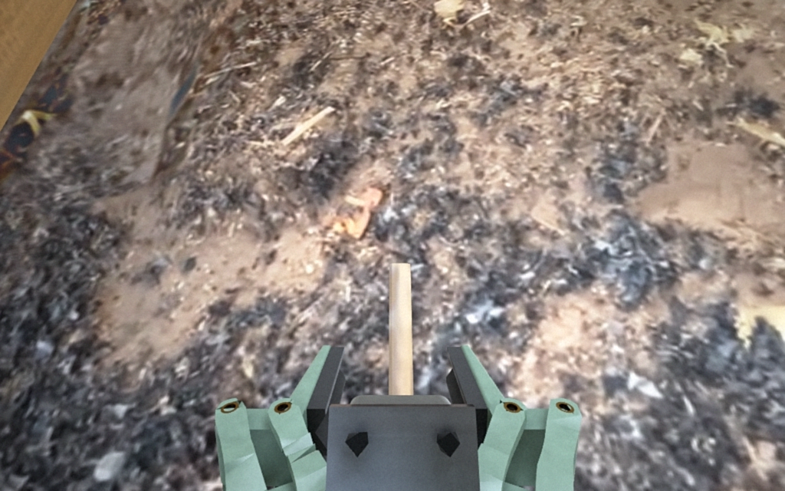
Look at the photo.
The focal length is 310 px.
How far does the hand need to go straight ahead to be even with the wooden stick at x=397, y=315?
3.1 centimetres
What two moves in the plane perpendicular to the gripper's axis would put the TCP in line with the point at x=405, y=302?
Right by 0.7 centimetres, up by 2.1 centimetres
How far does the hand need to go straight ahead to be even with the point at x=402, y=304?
3.5 centimetres
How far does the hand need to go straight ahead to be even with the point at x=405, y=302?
3.6 centimetres
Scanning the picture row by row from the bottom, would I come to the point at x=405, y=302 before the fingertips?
No
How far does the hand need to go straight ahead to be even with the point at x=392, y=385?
0.9 centimetres
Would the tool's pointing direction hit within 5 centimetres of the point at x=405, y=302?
Yes
